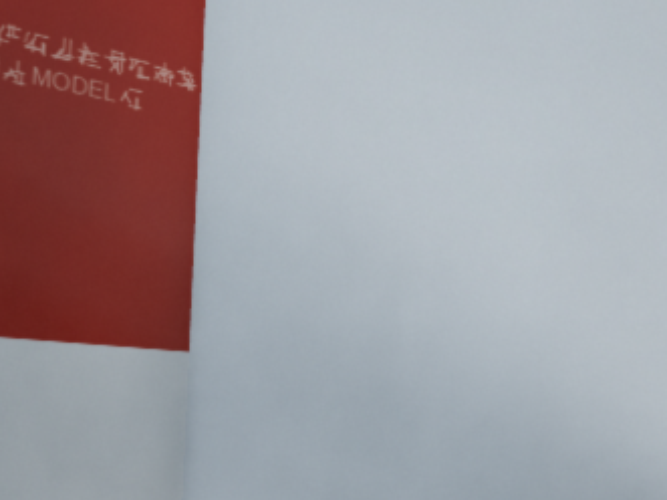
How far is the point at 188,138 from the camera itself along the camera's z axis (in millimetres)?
114

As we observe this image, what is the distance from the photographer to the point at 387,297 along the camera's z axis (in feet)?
0.387

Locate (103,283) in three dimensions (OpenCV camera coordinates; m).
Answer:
(-0.023, 0.003, 0.107)

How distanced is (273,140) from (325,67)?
0.010 m

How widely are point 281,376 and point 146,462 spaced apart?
0.055ft

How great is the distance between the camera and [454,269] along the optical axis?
4.75 inches

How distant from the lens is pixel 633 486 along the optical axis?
0.123m

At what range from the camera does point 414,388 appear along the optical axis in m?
0.117

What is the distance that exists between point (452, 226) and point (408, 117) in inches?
0.52

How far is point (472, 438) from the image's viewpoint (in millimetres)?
118

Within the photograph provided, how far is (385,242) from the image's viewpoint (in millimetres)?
119

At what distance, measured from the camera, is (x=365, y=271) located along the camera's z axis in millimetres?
118

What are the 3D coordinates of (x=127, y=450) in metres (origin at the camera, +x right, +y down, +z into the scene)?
(-0.021, 0.020, 0.106)

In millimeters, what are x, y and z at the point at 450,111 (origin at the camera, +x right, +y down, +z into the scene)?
(13, -16, 123)

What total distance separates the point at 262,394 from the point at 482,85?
44 millimetres

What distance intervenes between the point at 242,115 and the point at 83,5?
0.019 m

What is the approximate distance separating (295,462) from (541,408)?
0.029 metres

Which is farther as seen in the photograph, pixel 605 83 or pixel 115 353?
pixel 605 83

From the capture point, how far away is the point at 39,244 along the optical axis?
10.4 cm
